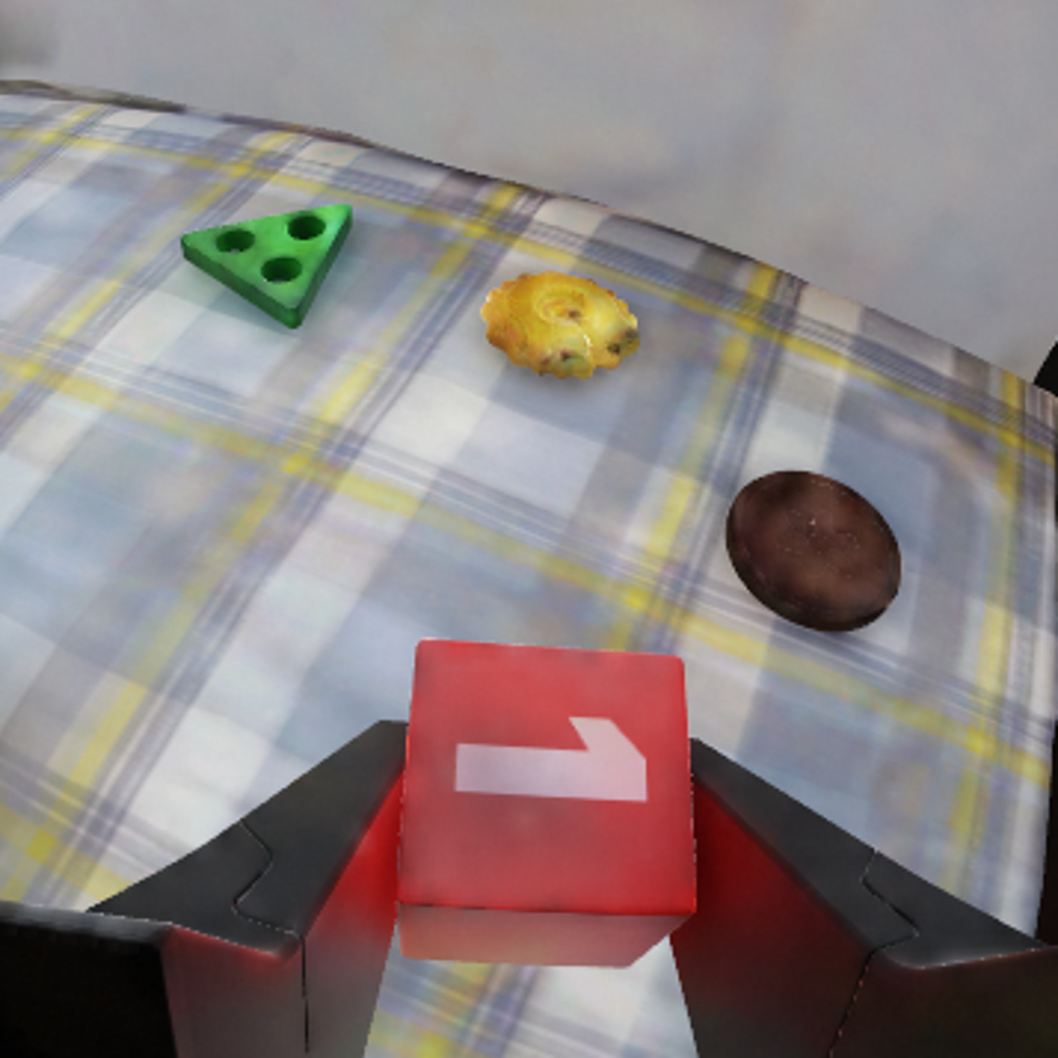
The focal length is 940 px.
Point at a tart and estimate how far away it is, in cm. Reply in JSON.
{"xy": [558, 336], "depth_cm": 24.0}
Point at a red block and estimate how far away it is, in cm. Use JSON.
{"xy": [526, 742], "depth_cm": 9.6}
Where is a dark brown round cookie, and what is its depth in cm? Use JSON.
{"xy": [798, 552], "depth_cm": 21.4}
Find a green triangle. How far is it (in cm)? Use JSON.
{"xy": [285, 256], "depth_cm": 25.5}
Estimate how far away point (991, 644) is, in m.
0.211
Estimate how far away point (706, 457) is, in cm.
23.5
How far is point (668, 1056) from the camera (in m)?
0.162
